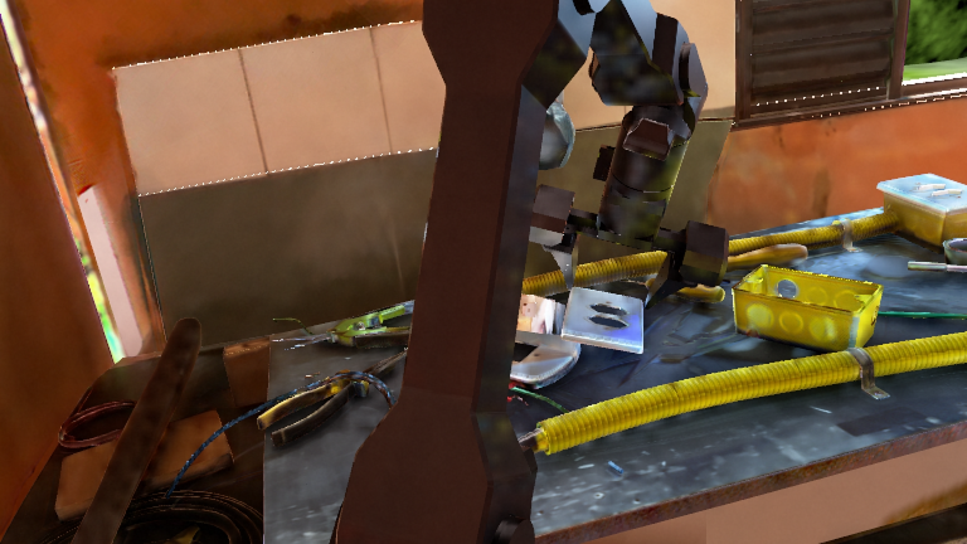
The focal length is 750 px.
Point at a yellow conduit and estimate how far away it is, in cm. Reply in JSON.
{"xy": [669, 399], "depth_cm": 56.0}
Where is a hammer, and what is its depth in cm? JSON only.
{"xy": [98, 523], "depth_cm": 60.9}
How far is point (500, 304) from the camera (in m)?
0.33
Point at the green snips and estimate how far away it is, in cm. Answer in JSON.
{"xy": [355, 326], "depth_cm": 77.1}
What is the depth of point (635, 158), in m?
0.61
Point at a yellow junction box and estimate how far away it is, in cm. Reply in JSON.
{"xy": [825, 317], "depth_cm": 63.3}
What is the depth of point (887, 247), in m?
0.85
